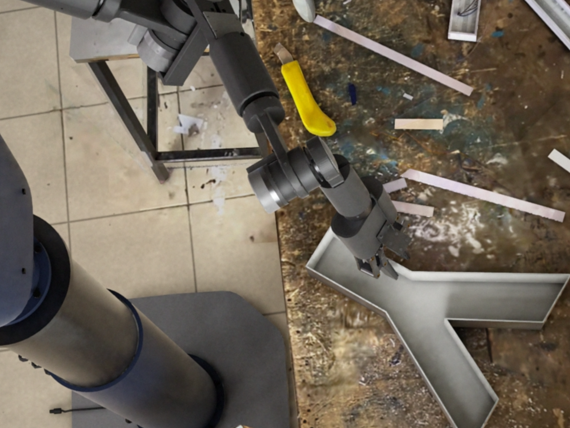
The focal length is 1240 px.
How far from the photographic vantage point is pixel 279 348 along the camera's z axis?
2792 mm

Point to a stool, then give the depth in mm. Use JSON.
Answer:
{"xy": [111, 36], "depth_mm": 2252}

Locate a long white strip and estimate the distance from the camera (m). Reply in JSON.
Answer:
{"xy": [460, 87], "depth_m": 1.916}

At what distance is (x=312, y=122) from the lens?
1912 millimetres

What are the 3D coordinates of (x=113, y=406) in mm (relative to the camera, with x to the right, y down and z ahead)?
(-307, 345, 2217)

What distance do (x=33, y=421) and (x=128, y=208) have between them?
54.6cm

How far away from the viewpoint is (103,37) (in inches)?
88.72

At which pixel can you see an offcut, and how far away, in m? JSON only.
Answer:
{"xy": [417, 125], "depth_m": 1.907}

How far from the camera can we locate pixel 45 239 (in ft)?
5.431

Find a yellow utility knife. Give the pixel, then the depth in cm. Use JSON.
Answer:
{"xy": [300, 92], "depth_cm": 192.9}

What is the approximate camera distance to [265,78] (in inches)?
61.42

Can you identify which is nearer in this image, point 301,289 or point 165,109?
point 301,289

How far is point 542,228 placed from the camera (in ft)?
6.041

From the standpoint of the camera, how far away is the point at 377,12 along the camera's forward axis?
1972mm

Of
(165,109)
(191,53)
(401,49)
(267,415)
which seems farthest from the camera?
(165,109)

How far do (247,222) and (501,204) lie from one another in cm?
114.6

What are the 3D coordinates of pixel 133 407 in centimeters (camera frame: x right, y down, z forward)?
(-27.7, 35.4, 225.7)

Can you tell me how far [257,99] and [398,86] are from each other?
0.447 m

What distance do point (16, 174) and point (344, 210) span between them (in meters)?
0.417

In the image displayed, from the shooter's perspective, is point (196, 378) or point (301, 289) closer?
point (301, 289)

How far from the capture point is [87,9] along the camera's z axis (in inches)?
63.57
